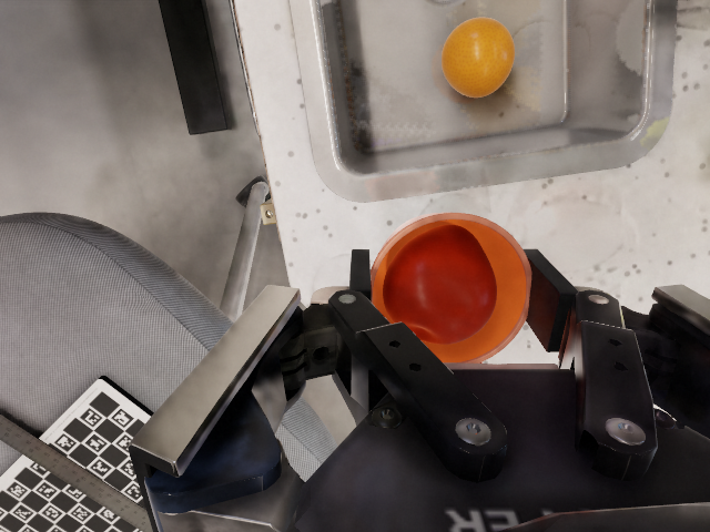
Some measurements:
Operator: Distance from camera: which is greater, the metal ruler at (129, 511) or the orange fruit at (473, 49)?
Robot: the metal ruler
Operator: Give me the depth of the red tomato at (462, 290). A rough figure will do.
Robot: about 15 cm
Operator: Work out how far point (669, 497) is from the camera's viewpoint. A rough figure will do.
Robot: about 7 cm
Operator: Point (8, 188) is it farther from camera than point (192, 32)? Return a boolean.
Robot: true
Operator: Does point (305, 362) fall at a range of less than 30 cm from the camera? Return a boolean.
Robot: true
